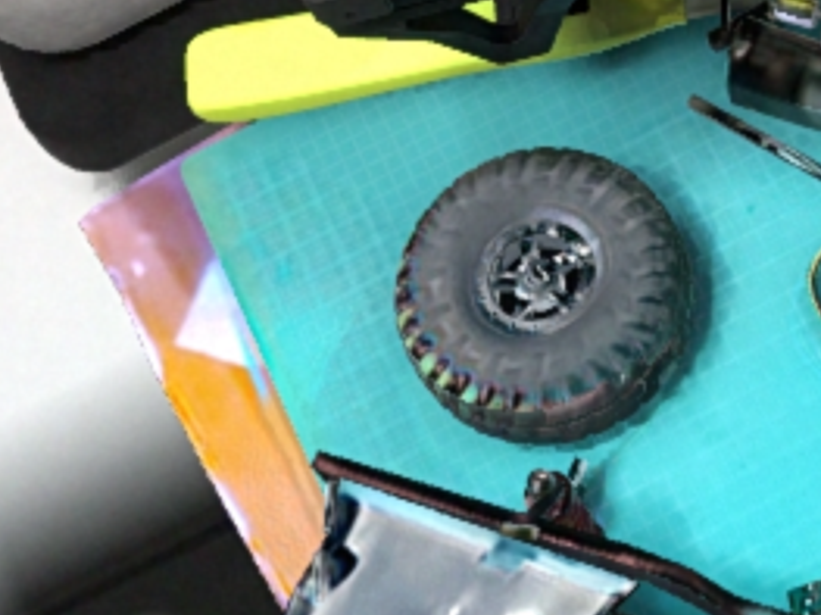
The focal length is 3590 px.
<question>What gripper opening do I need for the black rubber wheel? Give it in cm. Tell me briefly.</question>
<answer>7.5 centimetres wide.</answer>
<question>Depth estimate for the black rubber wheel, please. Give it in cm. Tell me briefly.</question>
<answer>It's roughly 90.2 centimetres from the lens.</answer>
